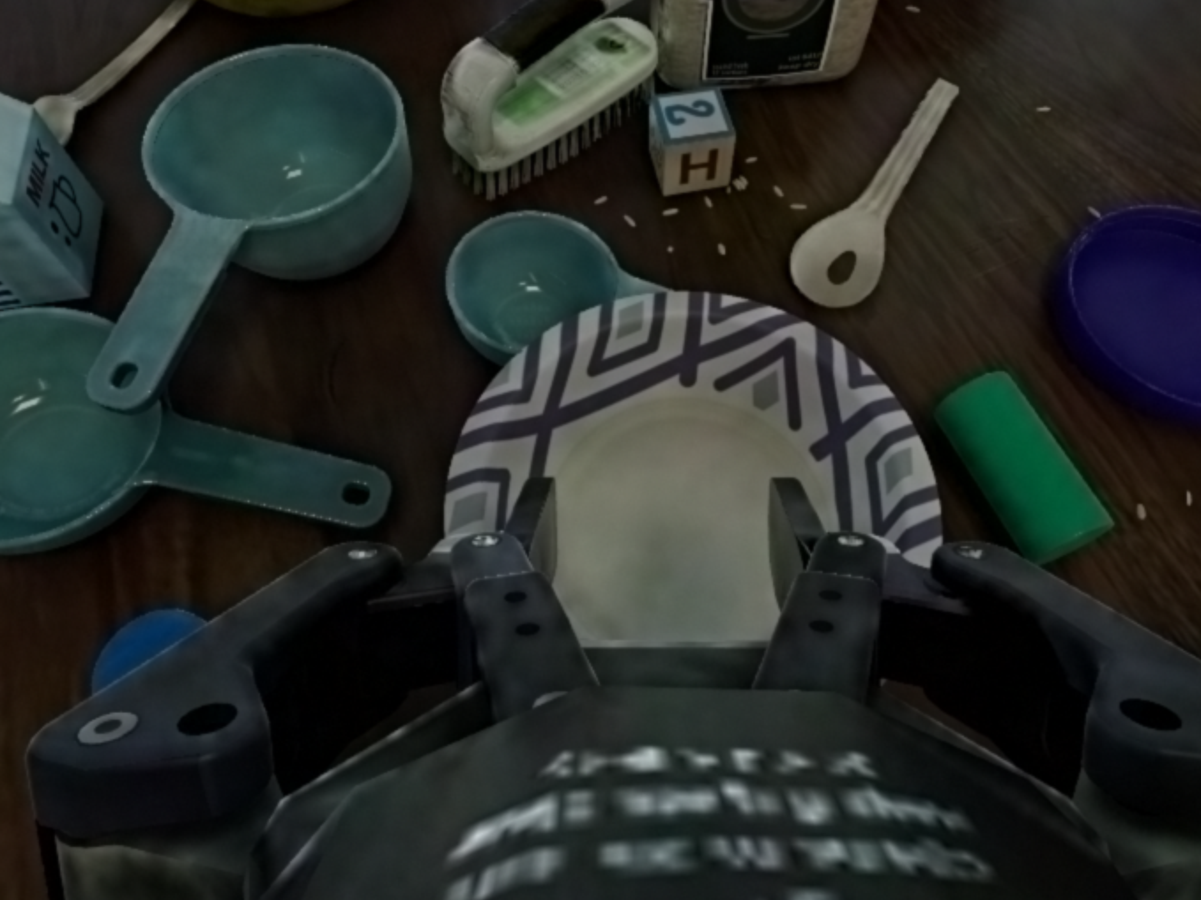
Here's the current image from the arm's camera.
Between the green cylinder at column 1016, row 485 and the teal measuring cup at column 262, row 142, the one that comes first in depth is the green cylinder.
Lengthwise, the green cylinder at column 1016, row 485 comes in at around 6.3 cm.
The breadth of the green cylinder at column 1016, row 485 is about 2.8 cm.
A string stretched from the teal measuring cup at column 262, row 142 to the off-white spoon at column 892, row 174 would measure 26.8 cm.
